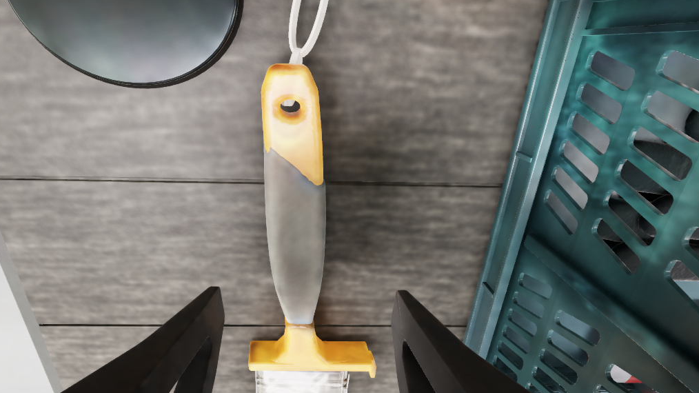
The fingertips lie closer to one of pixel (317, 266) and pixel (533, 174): pixel (317, 266).
